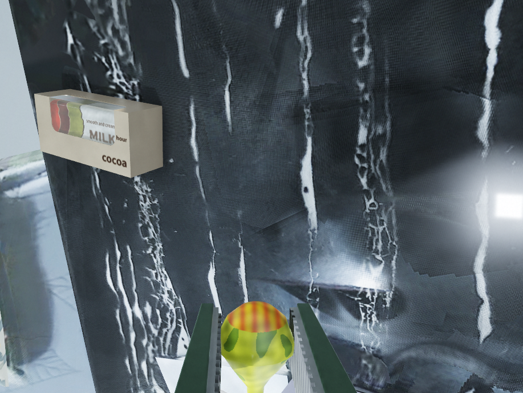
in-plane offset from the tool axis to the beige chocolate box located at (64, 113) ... Left by 134 millimeters, up by 76 millimeters.
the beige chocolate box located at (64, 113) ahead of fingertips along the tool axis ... 195 millimeters.
